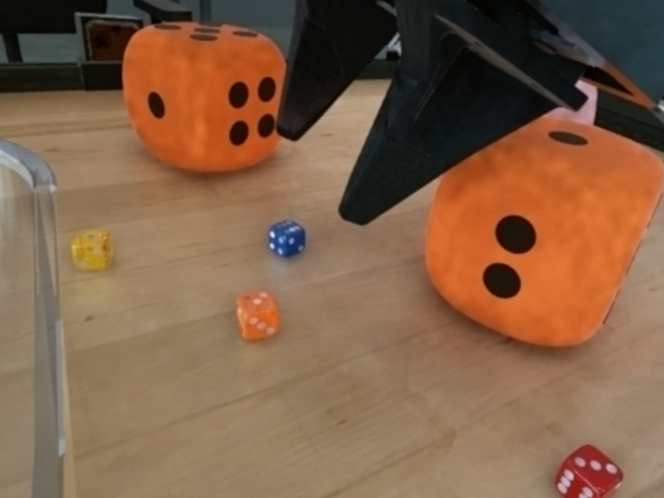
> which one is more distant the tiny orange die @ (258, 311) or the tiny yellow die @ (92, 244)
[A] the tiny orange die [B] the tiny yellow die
B
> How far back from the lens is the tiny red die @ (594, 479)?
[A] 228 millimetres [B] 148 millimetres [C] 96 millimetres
B
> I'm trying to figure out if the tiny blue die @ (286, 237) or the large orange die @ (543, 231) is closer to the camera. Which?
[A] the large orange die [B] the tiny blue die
A
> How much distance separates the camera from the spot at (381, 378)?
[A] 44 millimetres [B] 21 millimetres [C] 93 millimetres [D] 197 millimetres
D
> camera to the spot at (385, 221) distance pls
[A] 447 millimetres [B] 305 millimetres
B
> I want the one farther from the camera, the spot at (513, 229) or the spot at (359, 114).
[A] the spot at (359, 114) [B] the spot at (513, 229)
A
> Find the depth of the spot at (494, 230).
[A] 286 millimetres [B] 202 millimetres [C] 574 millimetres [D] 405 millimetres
B
